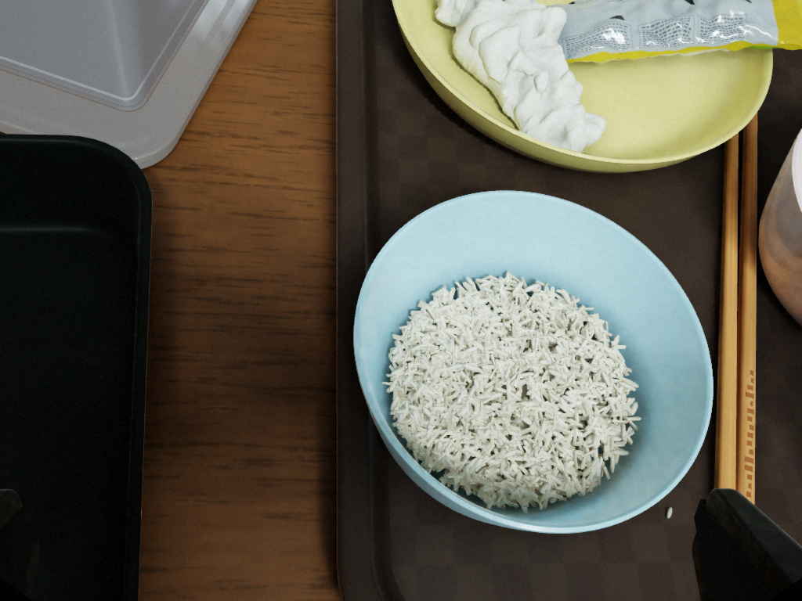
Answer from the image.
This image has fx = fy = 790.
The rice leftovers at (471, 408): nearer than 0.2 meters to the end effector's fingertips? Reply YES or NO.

YES

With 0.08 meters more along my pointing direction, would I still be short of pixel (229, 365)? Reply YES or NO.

YES

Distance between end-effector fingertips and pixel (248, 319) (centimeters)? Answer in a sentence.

The gap from the gripper tips to pixel (248, 319) is around 20.3 centimeters.

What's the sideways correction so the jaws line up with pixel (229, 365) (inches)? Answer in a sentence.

Lining my fingers up with pixel (229, 365) takes a sideways move of 2.3 inches left.

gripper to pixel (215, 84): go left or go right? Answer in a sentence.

The lateral correction needed for pixel (215, 84) is to the left.

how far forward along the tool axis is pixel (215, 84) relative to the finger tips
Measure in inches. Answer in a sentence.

Only counting the approach direction, pixel (215, 84) is forward of the fingertip plane by 10.7 inches.

